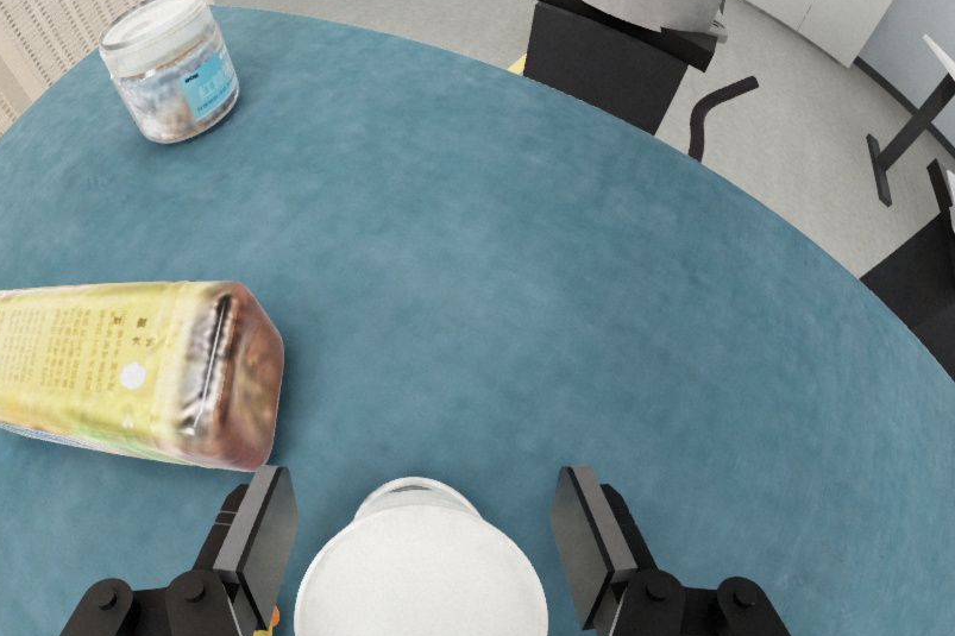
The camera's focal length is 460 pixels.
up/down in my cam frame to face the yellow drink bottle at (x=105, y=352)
up
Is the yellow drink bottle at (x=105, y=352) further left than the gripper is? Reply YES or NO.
YES
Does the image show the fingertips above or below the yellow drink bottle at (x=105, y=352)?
below
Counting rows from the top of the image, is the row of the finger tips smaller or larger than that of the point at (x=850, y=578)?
smaller
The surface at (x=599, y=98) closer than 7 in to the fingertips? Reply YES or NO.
NO
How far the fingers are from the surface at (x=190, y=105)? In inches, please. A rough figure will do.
10 in
